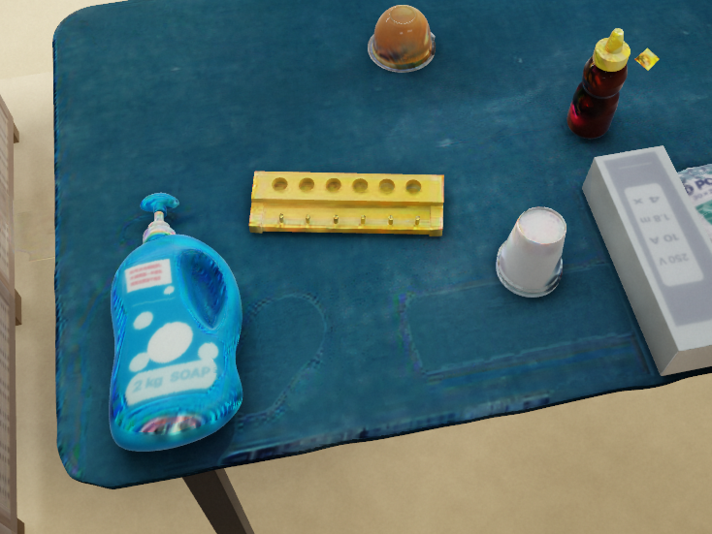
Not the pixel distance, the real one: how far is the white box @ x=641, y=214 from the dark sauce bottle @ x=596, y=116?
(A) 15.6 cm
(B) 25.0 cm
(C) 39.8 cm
A
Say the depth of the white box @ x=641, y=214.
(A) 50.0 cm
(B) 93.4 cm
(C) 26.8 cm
B
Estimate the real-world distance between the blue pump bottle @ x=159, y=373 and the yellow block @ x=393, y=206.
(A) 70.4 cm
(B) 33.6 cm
B
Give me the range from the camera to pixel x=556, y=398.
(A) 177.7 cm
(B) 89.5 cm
B
